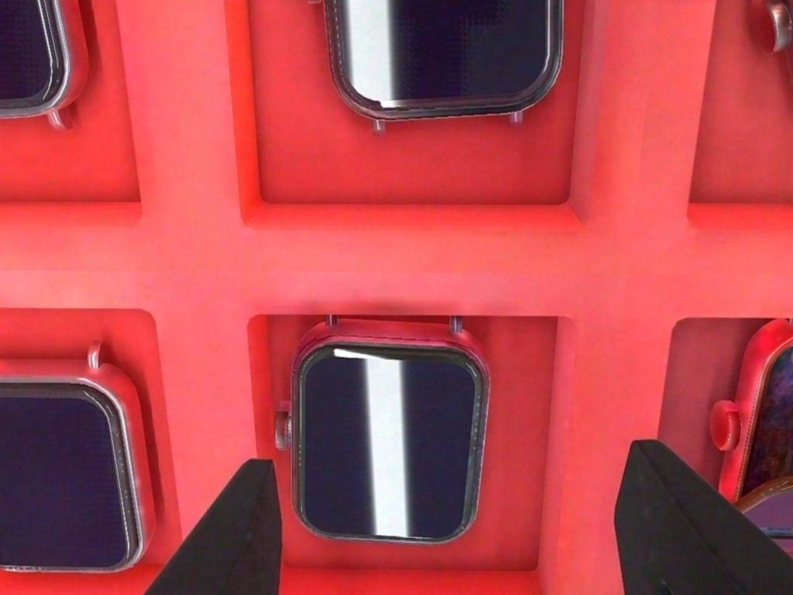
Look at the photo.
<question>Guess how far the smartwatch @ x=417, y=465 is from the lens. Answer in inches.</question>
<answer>about 5.7 inches</answer>
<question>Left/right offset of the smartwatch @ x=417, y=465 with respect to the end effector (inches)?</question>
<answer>0.1 inches left</answer>
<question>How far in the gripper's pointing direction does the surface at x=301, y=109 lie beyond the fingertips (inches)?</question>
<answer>about 2.5 inches</answer>
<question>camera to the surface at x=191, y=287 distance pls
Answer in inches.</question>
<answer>about 5.1 inches</answer>
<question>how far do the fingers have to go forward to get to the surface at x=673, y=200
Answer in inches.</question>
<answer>about 1.8 inches</answer>
